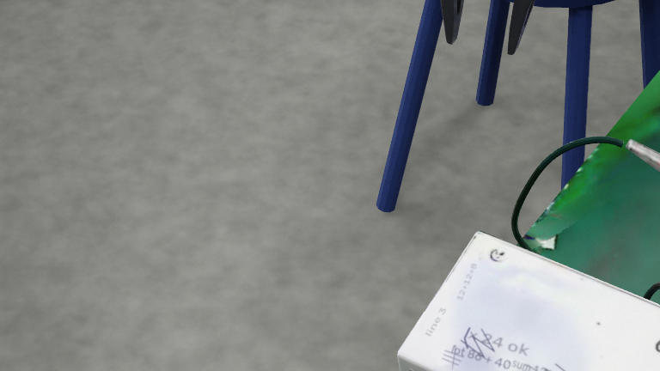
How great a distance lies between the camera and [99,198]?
230.0cm

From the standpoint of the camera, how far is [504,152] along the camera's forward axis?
7.783ft

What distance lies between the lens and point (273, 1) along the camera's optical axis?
2.68 m

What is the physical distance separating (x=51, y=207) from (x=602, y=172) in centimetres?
125.2

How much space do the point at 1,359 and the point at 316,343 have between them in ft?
1.39

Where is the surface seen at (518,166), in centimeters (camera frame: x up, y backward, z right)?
(2.9, -234.8, 28.8)

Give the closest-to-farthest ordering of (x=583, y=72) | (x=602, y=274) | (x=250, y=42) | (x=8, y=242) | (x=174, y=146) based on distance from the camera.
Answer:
(x=602, y=274)
(x=583, y=72)
(x=8, y=242)
(x=174, y=146)
(x=250, y=42)

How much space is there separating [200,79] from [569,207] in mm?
1410

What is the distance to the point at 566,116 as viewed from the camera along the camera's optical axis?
78.95 inches

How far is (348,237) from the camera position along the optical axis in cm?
223.4

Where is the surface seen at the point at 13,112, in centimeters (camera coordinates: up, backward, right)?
(11.6, -245.4, -50.5)

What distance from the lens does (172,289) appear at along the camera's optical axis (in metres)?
2.16

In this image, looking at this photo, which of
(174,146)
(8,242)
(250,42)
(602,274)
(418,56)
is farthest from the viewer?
(250,42)

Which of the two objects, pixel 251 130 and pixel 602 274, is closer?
pixel 602 274

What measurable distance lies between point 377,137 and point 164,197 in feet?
1.15

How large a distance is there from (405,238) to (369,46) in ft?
1.53

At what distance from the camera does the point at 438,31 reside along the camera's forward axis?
2072 mm

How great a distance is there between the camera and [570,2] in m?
1.89

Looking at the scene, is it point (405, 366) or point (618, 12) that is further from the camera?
point (618, 12)

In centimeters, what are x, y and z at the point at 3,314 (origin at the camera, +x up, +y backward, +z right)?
(-17.8, -212.5, -45.0)

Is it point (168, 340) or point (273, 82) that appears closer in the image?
point (168, 340)

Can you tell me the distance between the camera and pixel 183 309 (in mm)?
2129

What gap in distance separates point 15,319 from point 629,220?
3.839ft
